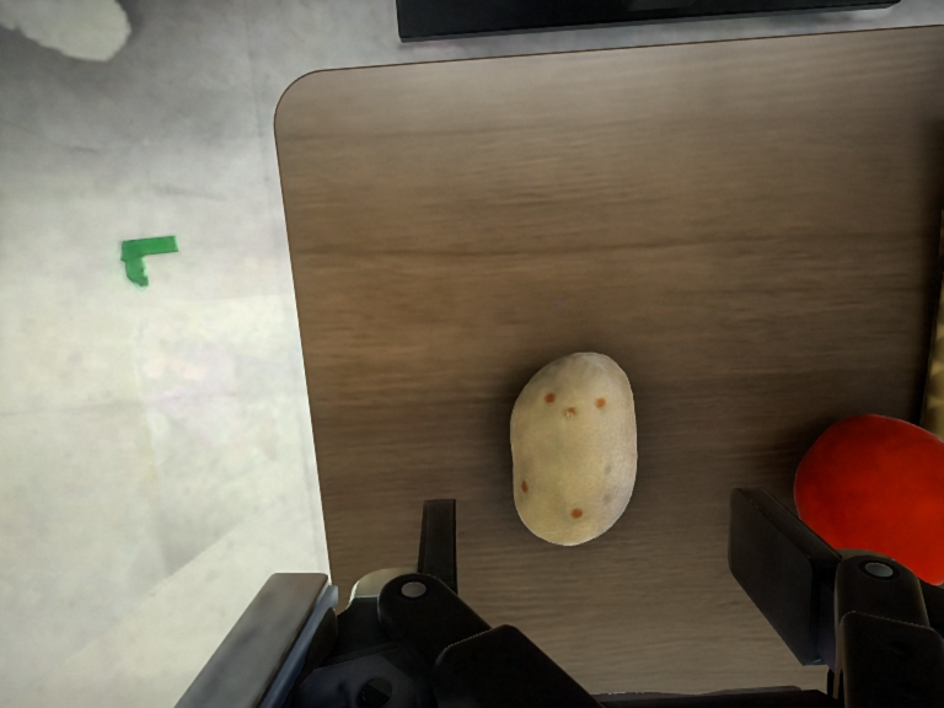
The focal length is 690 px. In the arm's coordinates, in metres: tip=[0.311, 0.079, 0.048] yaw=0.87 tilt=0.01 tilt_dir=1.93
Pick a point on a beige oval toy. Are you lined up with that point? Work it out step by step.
Beige oval toy: at (569, 405)
Spot straight below the gripper: (566, 473)
Offset right in the image: about 0.002 m
Offset up in the image: about 0.020 m
Image right, in the arm's axes = (cos(yaw), sin(yaw)) = (cos(0.87), sin(0.87)) = (0.645, 0.764)
Image up, in the arm's axes = (-sin(yaw), cos(yaw)) = (-0.764, 0.645)
Move = offset right * image right + offset up * image up = 0.002 * (0.645, 0.764) + 0.020 * (-0.764, 0.645) = (-0.014, 0.014) m
Target = tip + move = (0.311, 0.079) + (-0.014, 0.014) = (0.297, 0.093) m
Distance to move = sqrt((-0.014)^2 + 0.014^2) = 0.01980 m
Lined up (within 0.02 m)? 0.01980 < 0.02, so yes
